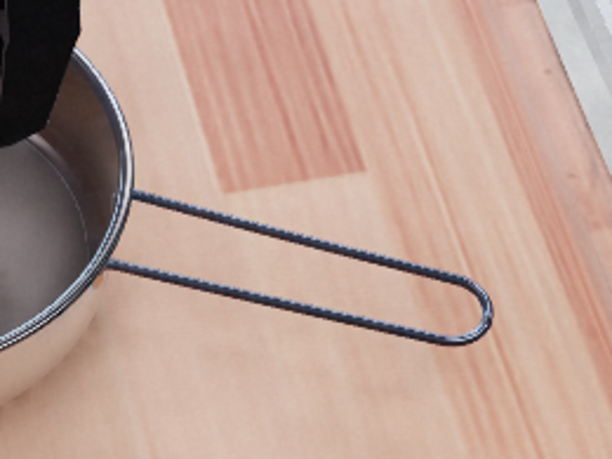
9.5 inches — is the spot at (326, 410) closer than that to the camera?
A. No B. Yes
A
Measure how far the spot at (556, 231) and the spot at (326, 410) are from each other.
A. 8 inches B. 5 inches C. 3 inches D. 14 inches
C
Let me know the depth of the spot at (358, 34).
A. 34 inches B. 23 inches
B
